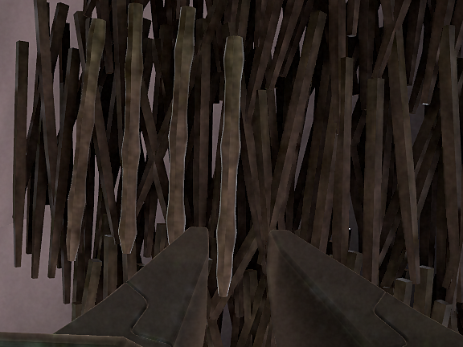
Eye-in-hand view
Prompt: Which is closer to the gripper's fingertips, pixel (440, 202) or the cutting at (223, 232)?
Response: The closer one is the cutting at (223, 232).

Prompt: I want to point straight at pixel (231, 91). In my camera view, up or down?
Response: Up.

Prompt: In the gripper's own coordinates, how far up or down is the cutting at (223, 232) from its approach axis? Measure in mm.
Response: Move 19 millimeters down.

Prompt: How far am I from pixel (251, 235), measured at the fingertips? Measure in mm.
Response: 58 millimeters.

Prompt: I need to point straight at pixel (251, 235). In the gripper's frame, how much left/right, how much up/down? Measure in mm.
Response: The gripper should go 9 millimeters right and 23 millimeters down.

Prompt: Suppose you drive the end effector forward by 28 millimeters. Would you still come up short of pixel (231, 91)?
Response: Yes.

